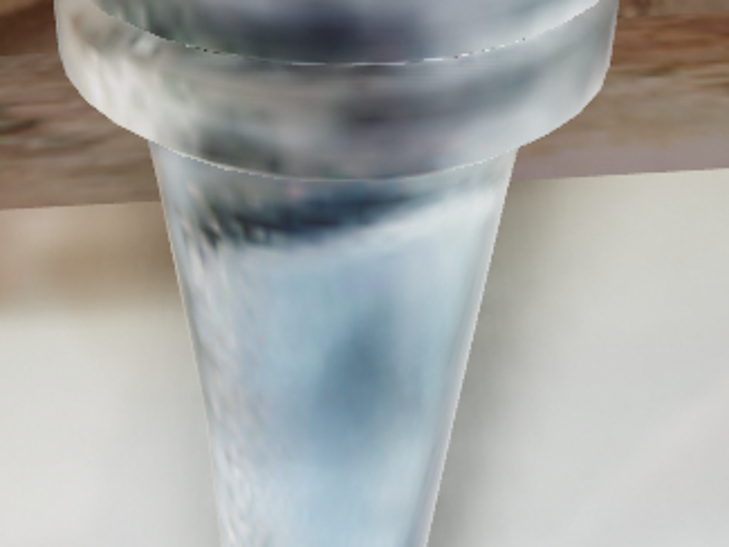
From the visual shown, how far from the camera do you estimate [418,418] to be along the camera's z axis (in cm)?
13.6

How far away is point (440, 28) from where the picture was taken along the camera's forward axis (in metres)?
0.10

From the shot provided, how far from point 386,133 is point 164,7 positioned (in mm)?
17

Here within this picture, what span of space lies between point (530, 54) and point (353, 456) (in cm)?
4.4

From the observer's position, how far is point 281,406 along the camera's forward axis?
13.1 centimetres

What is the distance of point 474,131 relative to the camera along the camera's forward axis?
0.352 feet

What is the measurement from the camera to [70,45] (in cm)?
11.4

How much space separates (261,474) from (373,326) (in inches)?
0.89

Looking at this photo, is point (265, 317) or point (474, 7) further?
point (265, 317)

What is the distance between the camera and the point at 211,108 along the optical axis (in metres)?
0.10

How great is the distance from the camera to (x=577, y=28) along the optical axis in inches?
4.38

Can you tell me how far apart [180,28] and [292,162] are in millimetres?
12

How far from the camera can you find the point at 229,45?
101mm

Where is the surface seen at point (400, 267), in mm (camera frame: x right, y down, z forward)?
(3, 0, 121)

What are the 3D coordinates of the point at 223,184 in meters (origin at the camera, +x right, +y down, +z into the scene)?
(-0.011, -0.007, 0.117)

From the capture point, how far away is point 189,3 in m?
0.10

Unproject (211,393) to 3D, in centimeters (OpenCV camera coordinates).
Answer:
(-1.4, 1.1, 13.7)

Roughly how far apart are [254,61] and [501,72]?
17 millimetres
